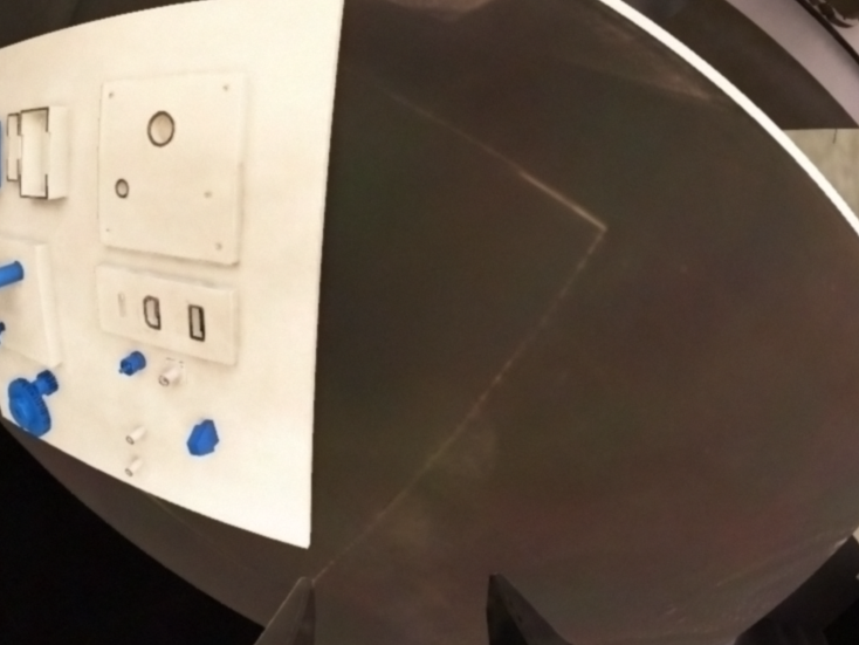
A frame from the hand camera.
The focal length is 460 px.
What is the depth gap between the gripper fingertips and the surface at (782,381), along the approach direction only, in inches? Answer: ~4.9 in
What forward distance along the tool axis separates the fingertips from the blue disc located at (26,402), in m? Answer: ~0.260 m
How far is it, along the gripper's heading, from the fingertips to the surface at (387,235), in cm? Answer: ~15.1 cm
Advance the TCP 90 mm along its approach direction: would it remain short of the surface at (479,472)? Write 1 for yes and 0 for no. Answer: 1
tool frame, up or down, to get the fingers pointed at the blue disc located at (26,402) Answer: down
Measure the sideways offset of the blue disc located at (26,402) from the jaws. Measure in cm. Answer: 34.5 cm to the left
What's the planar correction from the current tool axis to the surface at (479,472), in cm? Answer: 6.1 cm to the right; 3.6 cm down
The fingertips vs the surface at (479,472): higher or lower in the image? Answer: lower
